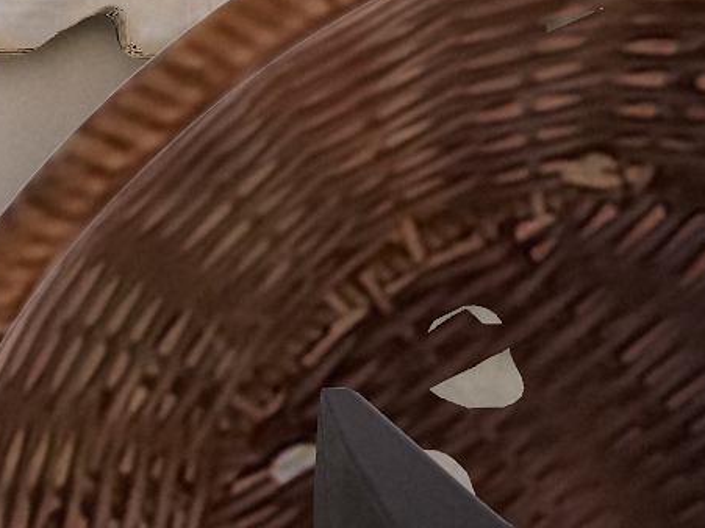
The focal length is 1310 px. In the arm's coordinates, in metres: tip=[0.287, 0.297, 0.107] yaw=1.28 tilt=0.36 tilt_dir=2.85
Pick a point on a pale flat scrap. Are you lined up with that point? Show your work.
Pale flat scrap: at (497, 391)
Where the gripper would land: (141, 280)
Gap right in the image ≈ 0.056 m
Gap up in the image ≈ -0.020 m
Image right, in the arm's axes = (cos(yaw), sin(yaw)) = (cos(1.28), sin(1.28)) = (0.287, 0.958)
Image up, in the arm's axes = (-sin(yaw), cos(yaw)) = (-0.958, 0.287)
Move = gap right × image right + gap up × image up = 0.056 × (0.287, 0.958) + (-0.020) × (-0.958, 0.287) = (0.035, 0.048) m
Goal = tip + move = (0.287, 0.297) + (0.035, 0.048) = (0.322, 0.345) m
Distance to move = √(0.035² + 0.048²) = 0.059 m
Lined up (within 0.02 m)? 0.059 ≥ 0.02, so no
